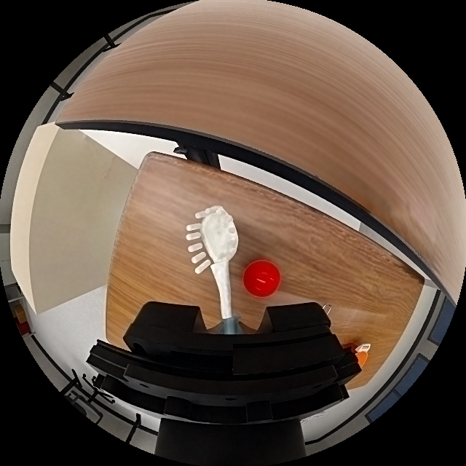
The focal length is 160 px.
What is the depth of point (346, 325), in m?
0.213
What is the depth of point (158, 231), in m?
0.210
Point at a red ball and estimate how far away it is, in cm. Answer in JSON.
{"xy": [263, 277], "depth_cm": 16.7}
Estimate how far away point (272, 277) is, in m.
0.168
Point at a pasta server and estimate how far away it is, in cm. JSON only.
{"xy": [223, 238], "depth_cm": 13.8}
